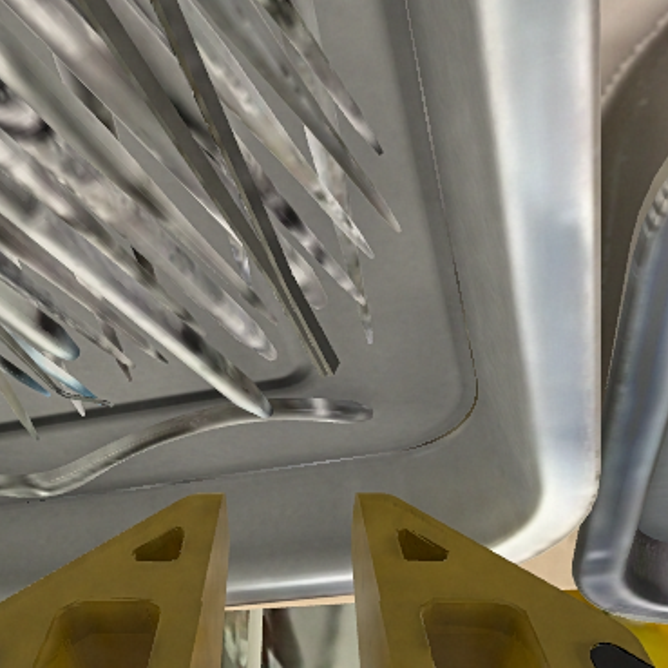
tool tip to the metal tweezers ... 6 cm
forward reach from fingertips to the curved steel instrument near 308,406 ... 5 cm
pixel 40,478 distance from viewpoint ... 21 cm
